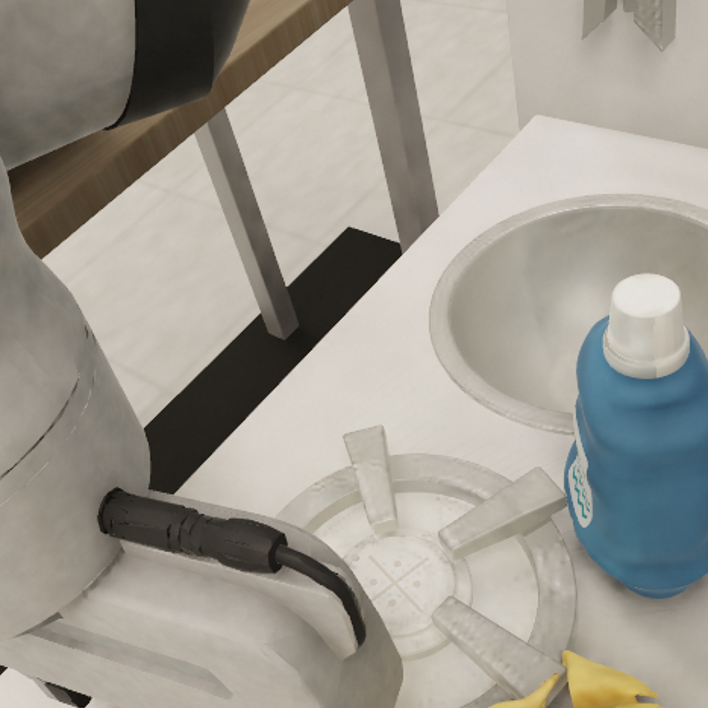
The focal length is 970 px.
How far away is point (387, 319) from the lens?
1.618 ft

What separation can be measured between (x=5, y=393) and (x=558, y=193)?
0.395m

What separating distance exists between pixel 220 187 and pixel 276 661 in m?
0.897

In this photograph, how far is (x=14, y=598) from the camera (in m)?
0.216

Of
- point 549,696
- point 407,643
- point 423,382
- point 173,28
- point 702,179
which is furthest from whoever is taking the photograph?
point 702,179

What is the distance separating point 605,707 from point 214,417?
0.878 m

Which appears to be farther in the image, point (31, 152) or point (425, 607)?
point (425, 607)

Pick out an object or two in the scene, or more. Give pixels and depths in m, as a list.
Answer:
- blue detergent bottle [643,443]: 0.306 m

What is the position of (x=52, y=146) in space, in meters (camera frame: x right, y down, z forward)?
(-0.084, -0.058, 0.264)

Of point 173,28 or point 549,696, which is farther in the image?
point 549,696

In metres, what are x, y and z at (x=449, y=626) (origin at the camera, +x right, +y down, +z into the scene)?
(0.033, 0.095, 0.345)

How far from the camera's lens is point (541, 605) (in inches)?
14.16

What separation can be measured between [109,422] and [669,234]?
363mm

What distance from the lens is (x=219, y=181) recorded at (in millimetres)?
1060

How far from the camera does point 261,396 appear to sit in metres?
1.166

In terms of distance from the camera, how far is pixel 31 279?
0.677ft

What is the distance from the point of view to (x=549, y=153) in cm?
55.9

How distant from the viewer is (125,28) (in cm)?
23.6
